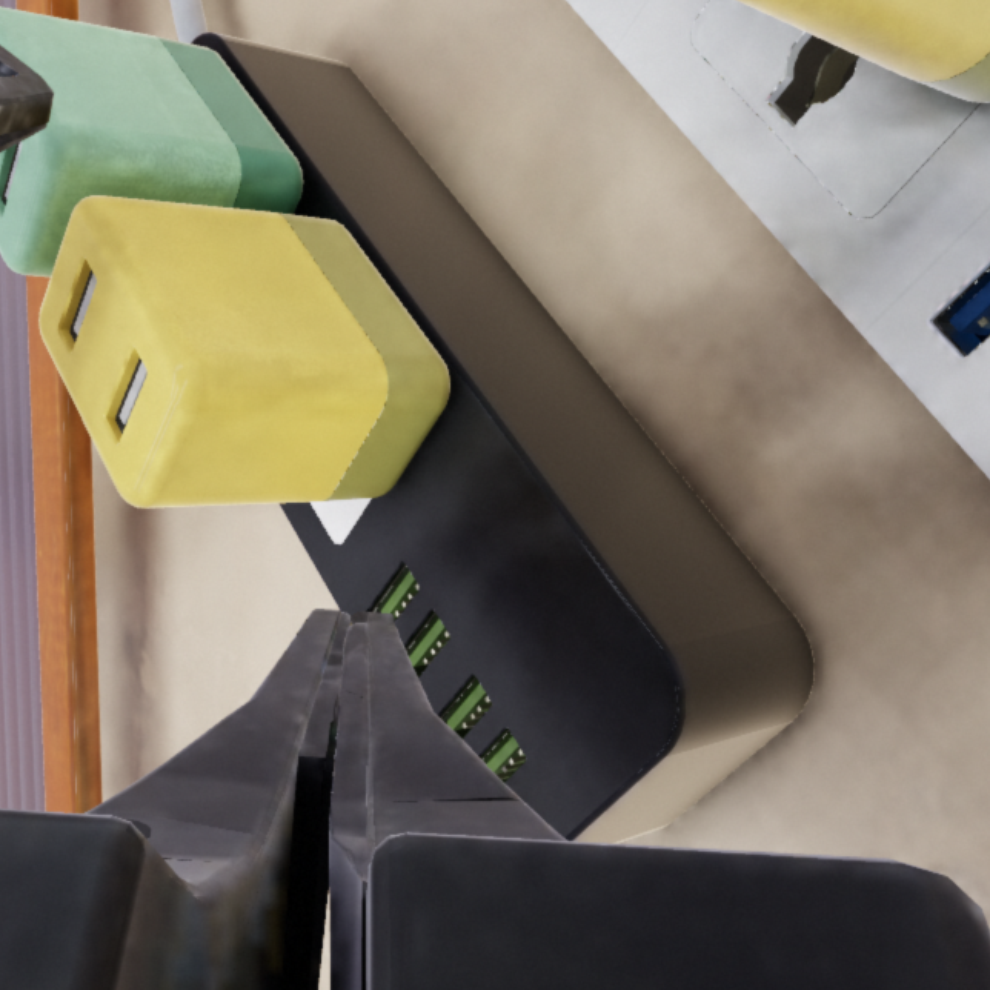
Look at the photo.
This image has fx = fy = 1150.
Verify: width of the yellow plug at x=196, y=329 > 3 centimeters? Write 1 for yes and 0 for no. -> 1
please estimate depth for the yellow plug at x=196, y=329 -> 0.14 meters
